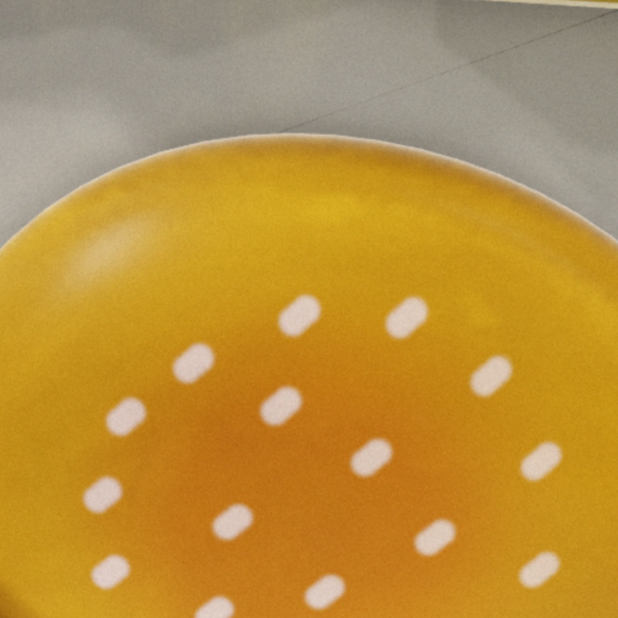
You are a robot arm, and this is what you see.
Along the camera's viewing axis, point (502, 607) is 7.8 cm out.
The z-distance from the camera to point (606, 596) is 7.8 cm.
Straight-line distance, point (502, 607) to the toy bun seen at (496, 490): 0.9 cm.
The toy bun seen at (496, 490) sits 7.6 cm from the camera.
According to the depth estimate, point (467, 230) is 7.5 cm from the camera.
